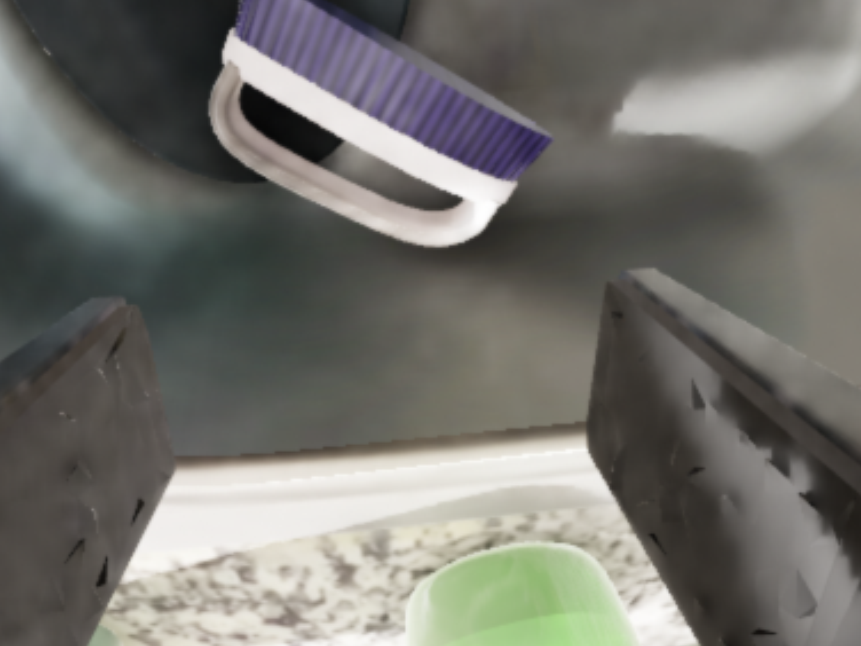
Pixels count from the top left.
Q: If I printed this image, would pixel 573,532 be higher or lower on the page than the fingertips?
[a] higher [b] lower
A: b
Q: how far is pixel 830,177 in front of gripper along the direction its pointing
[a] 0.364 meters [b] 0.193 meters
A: b
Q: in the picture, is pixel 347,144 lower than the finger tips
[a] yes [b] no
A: b
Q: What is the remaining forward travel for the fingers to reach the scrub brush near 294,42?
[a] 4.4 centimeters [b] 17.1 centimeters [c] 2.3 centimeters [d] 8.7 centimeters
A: b
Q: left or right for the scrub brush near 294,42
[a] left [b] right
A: a
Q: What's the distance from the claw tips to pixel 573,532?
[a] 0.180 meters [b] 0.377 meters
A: a
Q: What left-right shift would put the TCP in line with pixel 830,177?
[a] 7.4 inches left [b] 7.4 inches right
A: b
